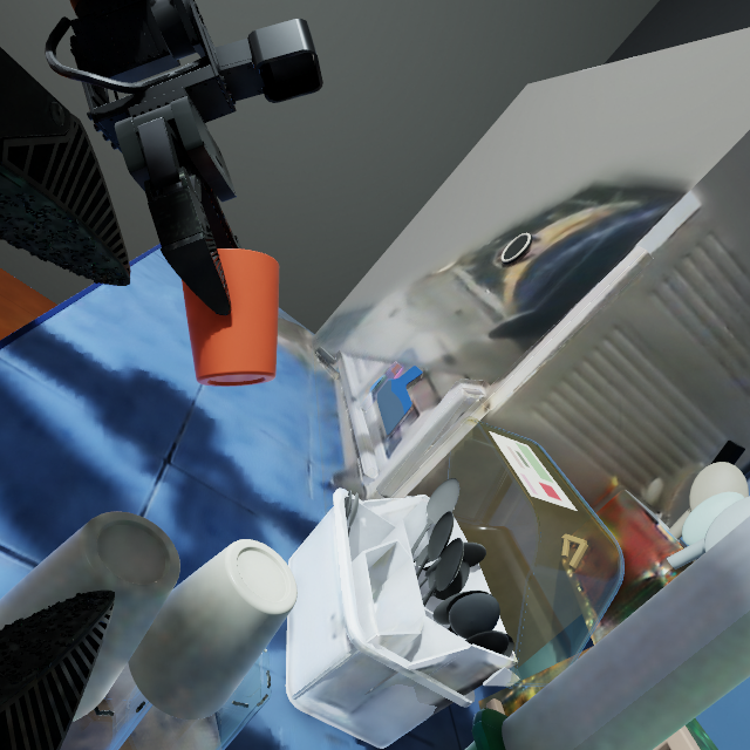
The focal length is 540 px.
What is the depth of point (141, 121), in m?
0.37
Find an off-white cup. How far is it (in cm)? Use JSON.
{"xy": [181, 655], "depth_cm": 29.2}
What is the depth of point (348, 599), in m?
0.45
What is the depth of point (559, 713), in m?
0.12
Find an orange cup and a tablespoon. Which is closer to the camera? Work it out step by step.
Orange cup: pixel (218, 349), depth ≈ 35.5 cm
Tablespoon: pixel (469, 622), depth ≈ 44.2 cm
Depths: 35.5 < 44.2
Answer: orange cup
